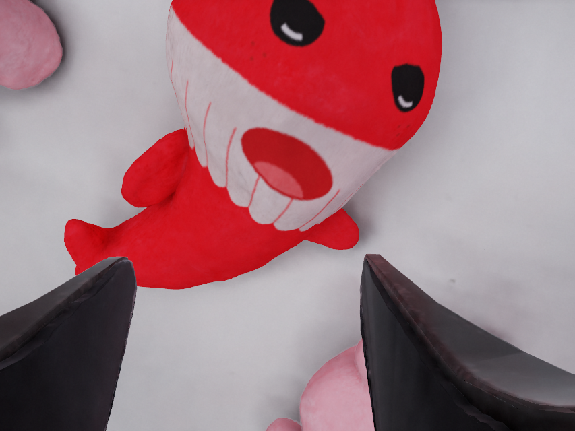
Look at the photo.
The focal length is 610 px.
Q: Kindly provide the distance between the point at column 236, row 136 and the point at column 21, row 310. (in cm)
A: 14.5 cm.
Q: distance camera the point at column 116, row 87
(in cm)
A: 33.4 cm.
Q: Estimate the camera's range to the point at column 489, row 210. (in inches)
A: 12.2 in.
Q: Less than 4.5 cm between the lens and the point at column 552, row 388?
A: No.
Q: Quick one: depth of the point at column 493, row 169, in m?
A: 0.305 m.
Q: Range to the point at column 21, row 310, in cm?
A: 10.3 cm.
